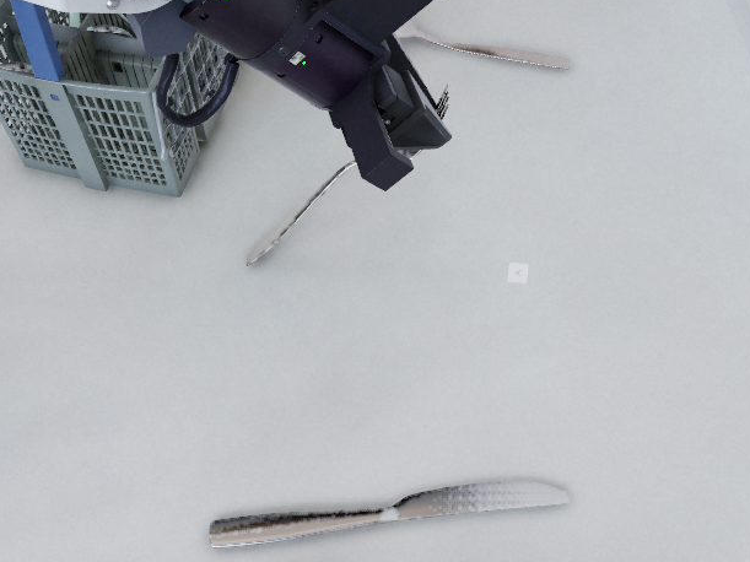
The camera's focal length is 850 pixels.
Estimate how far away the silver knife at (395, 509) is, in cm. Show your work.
True size ≈ 22.2 cm
Edges: (208, 535), (557, 488)
Size in pixels = √((557 − 208)² + (535 − 488)²) = 352 px
Depth = focal length × true size ÷ size in pixels = 850 × 22.2 ÷ 352 = 53.6 cm
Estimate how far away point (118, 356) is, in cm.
60.8
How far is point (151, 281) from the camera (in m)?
0.643
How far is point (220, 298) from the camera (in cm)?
63.3
